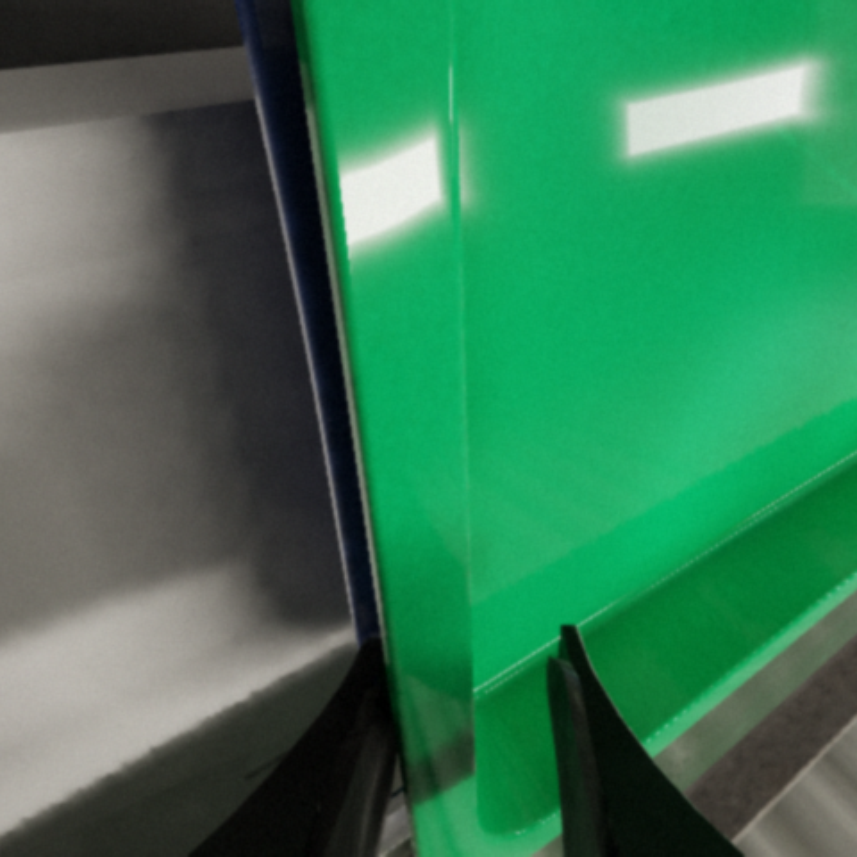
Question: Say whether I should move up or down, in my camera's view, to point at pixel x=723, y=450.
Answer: Should be up.

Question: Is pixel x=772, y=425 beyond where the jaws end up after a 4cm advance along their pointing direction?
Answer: yes

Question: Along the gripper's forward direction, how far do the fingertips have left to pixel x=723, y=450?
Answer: Approximately 6.9cm.

